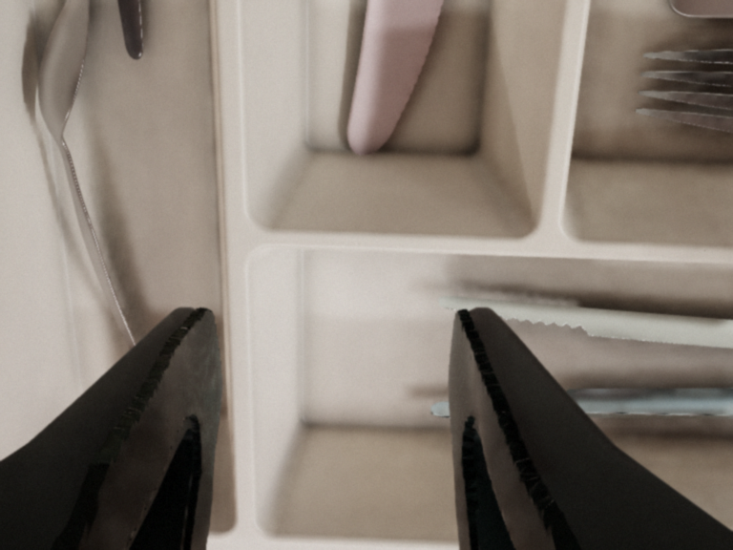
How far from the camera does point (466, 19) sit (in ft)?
0.778

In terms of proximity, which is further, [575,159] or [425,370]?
[425,370]

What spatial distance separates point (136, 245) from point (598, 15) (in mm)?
160

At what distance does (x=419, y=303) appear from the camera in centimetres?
27.3

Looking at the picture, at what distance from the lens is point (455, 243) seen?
213 millimetres

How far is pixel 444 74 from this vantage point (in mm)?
244

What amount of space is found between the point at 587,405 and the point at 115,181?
0.175m

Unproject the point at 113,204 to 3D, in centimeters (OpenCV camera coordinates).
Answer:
(-8.2, -2.3, 26.2)

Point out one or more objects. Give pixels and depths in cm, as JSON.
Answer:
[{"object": "plastic knife", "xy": [383, 75], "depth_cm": 24.0}, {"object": "silver utensil", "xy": [724, 120], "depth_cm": 23.6}]

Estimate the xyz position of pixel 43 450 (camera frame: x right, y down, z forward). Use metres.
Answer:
(-0.026, 0.014, 0.066)

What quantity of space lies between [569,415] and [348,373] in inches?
8.47

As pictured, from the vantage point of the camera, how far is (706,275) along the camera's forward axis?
0.267 metres

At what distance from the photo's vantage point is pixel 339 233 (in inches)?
8.40

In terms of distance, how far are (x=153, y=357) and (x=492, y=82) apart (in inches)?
6.93

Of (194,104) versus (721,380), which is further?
(721,380)

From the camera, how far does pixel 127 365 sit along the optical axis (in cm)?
8.2

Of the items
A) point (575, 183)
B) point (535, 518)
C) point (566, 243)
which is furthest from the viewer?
point (575, 183)

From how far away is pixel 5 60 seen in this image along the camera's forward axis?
0.753 ft
